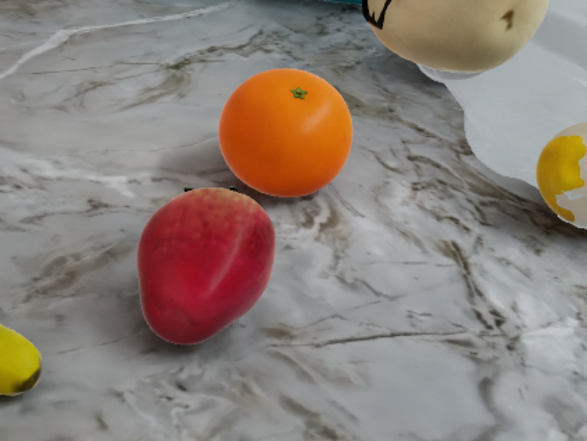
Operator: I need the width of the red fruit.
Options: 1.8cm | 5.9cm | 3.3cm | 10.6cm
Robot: 5.9cm
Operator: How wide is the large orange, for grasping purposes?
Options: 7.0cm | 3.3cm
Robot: 7.0cm
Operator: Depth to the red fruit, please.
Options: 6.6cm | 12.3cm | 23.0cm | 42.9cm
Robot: 42.9cm
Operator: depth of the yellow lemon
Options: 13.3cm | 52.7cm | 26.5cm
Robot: 52.7cm
